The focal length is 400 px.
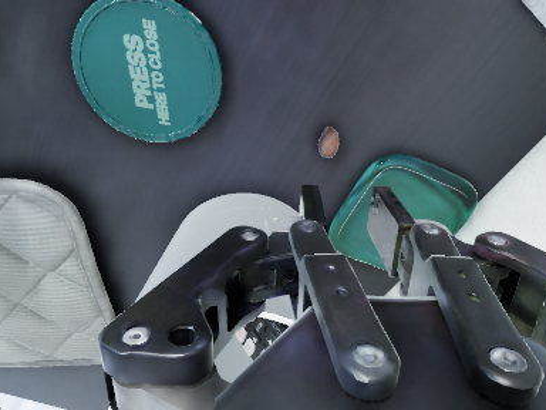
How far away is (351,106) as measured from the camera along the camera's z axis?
24.7cm

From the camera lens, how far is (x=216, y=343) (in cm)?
10.8

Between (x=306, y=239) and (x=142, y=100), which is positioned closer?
(x=306, y=239)

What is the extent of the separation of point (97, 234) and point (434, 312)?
278 millimetres

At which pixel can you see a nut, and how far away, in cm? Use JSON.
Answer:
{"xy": [329, 140], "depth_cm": 25.1}

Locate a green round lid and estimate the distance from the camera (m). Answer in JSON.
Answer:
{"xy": [147, 94], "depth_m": 0.238}

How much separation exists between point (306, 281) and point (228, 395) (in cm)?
3.5

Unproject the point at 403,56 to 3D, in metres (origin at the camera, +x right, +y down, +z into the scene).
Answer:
(0.075, -0.086, 0.230)

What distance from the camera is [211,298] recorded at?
10.0 cm

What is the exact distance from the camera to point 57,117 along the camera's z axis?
25.5cm

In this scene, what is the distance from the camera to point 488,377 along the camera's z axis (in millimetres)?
71

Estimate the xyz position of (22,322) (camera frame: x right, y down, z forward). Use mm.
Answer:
(-217, 101, 340)

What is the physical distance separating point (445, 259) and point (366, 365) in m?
0.045

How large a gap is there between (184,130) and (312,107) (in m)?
0.082

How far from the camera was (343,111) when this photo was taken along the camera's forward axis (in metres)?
0.249

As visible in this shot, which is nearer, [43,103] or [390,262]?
[390,262]

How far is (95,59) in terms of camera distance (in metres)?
0.227

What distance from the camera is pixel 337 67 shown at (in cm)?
23.4

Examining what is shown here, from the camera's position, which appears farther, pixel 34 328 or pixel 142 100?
pixel 34 328
